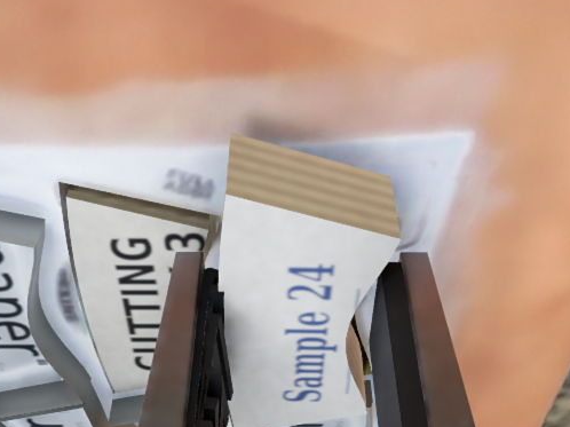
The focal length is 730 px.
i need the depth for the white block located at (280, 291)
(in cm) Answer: 9.8 cm
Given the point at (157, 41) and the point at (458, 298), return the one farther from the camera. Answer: The point at (458, 298)
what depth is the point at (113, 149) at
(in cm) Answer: 10.7 cm
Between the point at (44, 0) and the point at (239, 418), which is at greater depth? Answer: The point at (239, 418)
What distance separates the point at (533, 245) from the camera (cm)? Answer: 12.2 cm
